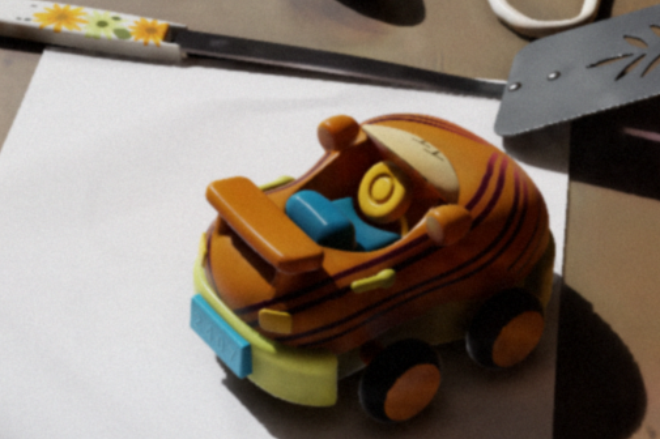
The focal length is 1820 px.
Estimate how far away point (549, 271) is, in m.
0.60
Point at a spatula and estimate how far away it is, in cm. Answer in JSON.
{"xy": [561, 63], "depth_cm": 71.9}
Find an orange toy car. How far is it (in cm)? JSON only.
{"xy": [271, 308], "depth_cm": 55.6}
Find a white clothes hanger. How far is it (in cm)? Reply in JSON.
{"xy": [594, 3], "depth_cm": 76.7}
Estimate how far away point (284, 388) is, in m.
0.57
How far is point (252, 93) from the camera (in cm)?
72.1
